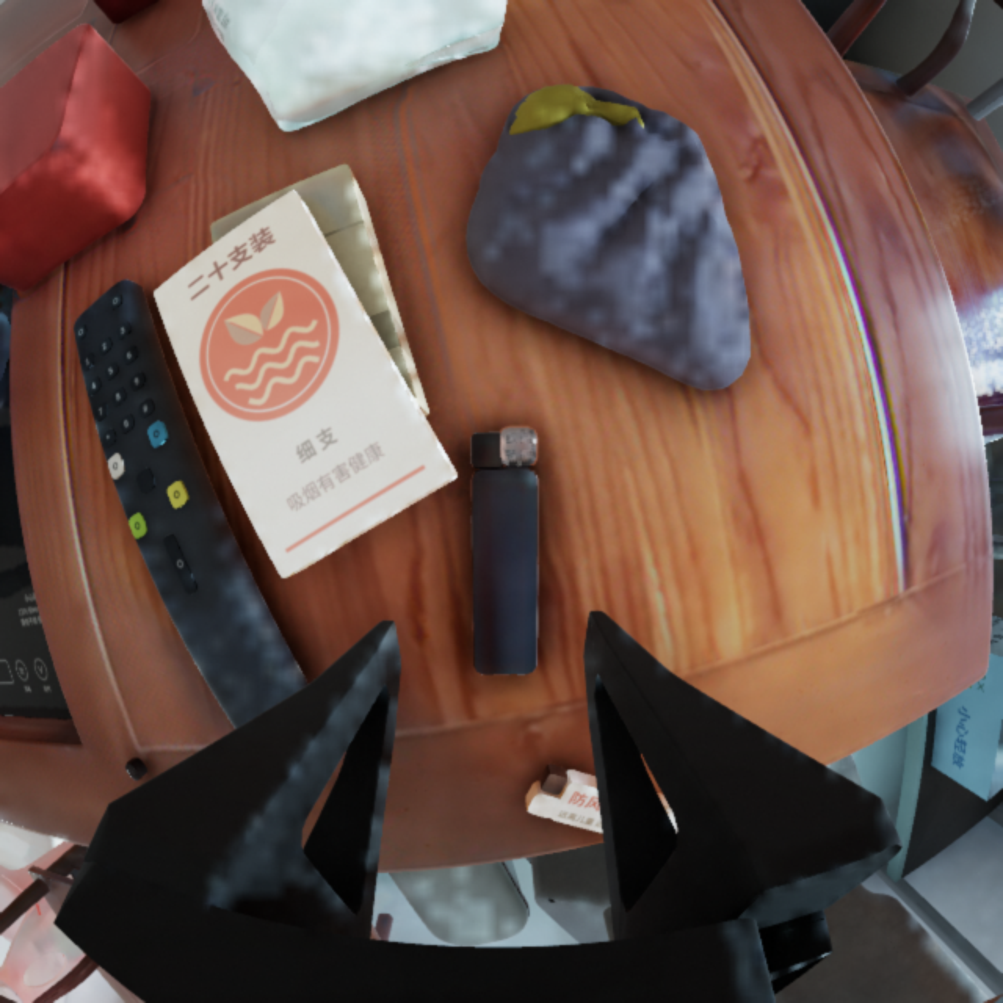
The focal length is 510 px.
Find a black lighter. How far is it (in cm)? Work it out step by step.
Position in the image: (496, 627)
Opposite edges: (504, 428), (504, 675)
Size in pixels = 675 - 428 = 247 px
Real size ≈ 7.8 cm
Depth = focal length · real size / size in pixels = 510 · 7.8 / 247 = 16.1 cm
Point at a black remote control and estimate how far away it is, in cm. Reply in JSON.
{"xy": [181, 488], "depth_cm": 14.7}
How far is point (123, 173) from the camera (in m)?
0.138
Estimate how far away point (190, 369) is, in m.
0.125
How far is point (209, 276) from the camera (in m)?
0.124
